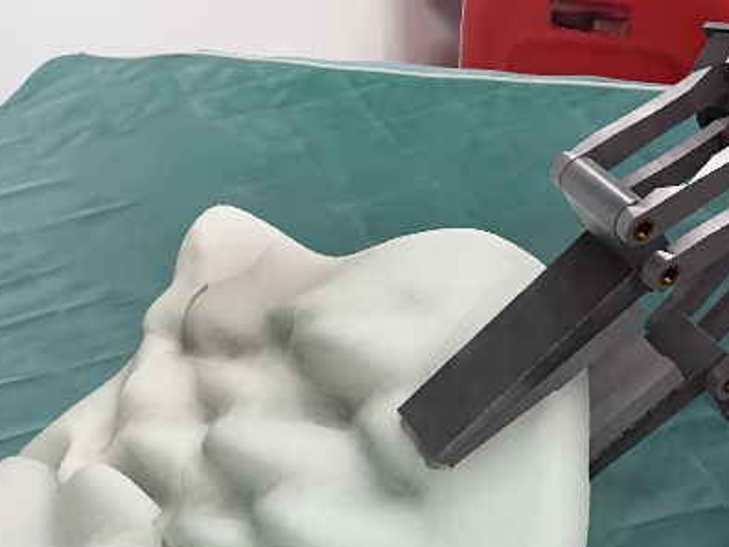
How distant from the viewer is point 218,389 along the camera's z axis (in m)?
0.409

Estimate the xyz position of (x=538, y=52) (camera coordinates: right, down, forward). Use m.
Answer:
(0.148, -0.188, 1.223)

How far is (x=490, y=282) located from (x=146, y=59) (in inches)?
22.77

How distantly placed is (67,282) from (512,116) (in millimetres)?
259

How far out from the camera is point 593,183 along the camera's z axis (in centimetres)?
33.3

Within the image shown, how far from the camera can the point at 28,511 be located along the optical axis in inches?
16.29

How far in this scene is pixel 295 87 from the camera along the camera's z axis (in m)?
0.833

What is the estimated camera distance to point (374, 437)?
0.360 m

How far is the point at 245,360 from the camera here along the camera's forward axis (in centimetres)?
42.5

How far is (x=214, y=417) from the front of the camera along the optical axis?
40.9 centimetres

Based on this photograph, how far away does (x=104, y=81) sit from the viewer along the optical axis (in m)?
0.889

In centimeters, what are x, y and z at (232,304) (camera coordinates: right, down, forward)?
(-4.2, 1.0, 44.5)

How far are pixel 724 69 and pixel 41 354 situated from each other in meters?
0.349

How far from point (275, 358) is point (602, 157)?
0.395 ft

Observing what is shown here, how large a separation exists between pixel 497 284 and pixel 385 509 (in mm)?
71

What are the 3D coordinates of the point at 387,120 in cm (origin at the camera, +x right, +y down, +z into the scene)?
(1.2, -8.3, 77.8)

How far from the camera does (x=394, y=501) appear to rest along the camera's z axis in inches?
14.00

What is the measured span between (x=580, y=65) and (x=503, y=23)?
77mm
